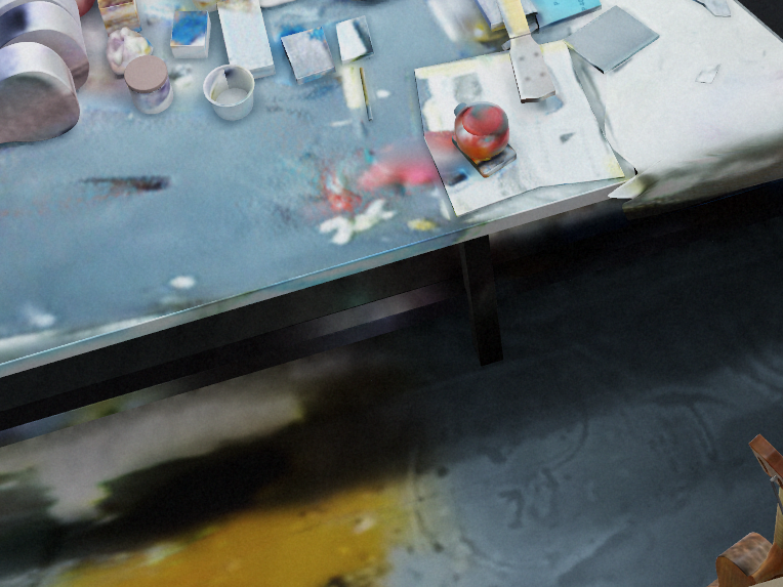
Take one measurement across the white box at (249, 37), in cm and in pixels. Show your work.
True span: about 7.7 cm
Opposite edges: (225, 43), (266, 33)
Span in pixels = sqrt((266 - 225)^2 + (43 - 33)^2) = 42 px
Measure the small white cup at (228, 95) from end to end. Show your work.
True span: about 10.0 cm
Opposite edges: (228, 64), (228, 119)
Span in pixels = 119 - 64 = 55 px
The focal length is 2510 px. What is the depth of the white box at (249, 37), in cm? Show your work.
Depth = focal length * true span / span in pixels = 2510 * 7.7 / 42 = 460.2 cm
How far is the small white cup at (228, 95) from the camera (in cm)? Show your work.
Depth = focal length * true span / span in pixels = 2510 * 10.0 / 55 = 456.4 cm
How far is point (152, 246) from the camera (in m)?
4.433
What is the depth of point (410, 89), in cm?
457.4
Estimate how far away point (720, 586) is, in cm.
356.3
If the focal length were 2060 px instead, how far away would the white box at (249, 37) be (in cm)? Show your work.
Depth = focal length * true span / span in pixels = 2060 * 7.7 / 42 = 377.7 cm
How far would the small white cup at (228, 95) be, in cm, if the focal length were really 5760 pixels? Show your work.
Depth = focal length * true span / span in pixels = 5760 * 10.0 / 55 = 1047.3 cm
